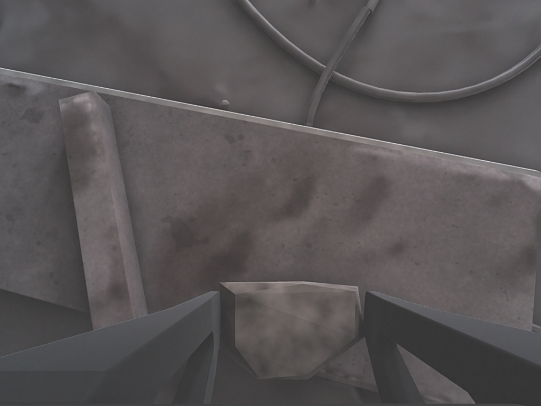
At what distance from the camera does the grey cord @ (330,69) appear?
~18.8 centimetres
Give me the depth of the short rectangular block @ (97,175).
~14.8 centimetres
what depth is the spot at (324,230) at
~15.8 centimetres
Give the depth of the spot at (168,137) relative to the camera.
~16.8 centimetres
